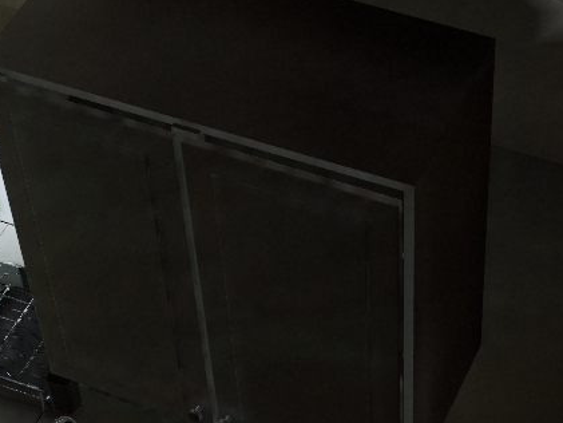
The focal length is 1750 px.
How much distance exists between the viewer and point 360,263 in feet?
9.474

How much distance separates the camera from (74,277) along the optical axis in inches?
129.80

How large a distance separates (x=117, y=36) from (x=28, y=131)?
0.223 metres

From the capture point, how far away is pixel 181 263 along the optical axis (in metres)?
3.119

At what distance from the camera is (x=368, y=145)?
2838 millimetres

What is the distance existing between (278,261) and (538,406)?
3.103ft

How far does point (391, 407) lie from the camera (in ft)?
10.340

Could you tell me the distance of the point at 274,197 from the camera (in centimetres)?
286.5

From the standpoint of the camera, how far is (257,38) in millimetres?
3030

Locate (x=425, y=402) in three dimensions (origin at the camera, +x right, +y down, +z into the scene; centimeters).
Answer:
(27.2, 35.9, 328.1)

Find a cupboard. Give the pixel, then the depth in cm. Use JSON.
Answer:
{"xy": [312, 267], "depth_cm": 295.3}

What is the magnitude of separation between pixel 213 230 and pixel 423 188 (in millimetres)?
400

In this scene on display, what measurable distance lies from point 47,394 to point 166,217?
111.0 cm

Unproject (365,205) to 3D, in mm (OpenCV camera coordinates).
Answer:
(134, -10, 2784)

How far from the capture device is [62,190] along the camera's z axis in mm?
3114
